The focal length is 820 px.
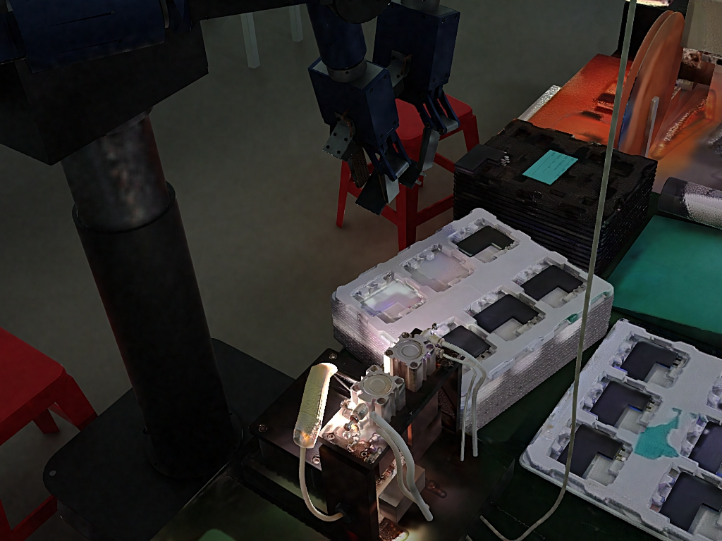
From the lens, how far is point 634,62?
4.587 ft

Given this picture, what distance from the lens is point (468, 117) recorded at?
96.27 inches

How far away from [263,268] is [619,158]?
4.772 ft

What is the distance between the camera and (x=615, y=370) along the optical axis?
1184 mm

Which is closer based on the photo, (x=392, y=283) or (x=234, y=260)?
(x=392, y=283)

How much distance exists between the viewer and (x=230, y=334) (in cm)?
242.0

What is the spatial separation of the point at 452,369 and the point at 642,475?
299 millimetres

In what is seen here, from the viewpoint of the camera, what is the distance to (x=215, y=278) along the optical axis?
103.22 inches

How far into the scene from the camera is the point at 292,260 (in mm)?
2669

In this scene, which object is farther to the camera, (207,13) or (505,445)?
(505,445)

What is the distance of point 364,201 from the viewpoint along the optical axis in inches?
39.94

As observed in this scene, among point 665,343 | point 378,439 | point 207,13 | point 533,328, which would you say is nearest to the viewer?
point 207,13

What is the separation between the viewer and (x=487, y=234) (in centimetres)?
132.9

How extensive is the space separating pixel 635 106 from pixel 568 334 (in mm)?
506

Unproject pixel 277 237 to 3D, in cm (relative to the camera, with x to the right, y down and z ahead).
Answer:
(-28.3, -11.1, 276.8)

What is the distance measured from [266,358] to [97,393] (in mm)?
476

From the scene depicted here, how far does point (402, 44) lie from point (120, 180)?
19.25 inches

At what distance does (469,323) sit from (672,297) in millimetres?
363

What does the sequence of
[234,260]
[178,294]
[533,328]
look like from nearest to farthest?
1. [533,328]
2. [178,294]
3. [234,260]

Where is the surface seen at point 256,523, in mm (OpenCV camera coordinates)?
(-134, 323, 1043)

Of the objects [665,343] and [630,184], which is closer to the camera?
[665,343]

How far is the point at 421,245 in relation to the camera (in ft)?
4.29

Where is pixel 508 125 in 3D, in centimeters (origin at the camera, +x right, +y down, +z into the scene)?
(27.5, -27.2, 152.5)
